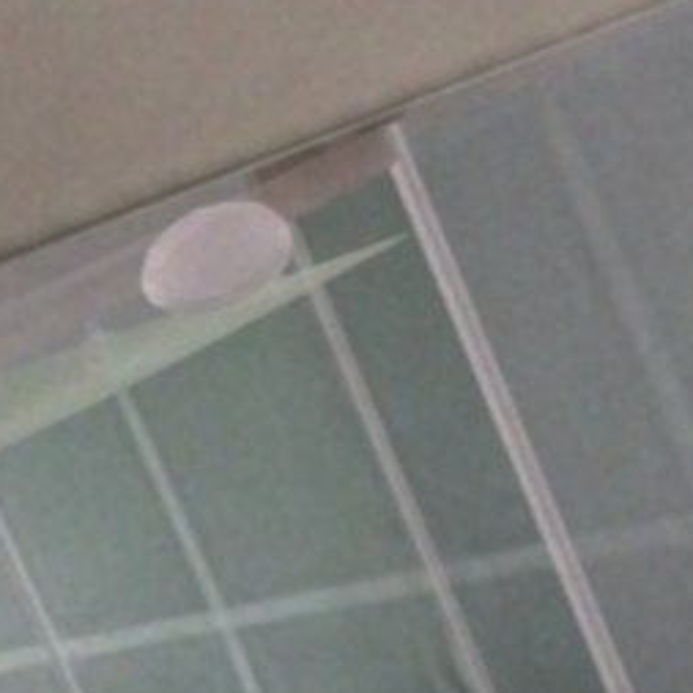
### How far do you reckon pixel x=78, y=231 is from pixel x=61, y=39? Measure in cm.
Approx. 0.9 cm.

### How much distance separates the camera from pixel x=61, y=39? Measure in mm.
Approx. 73 mm.

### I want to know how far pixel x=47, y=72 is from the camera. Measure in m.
Approx. 0.072 m.

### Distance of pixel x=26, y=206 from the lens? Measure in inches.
Approx. 2.7 in.

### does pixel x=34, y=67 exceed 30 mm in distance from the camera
Yep.

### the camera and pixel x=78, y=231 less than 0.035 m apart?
Nope.

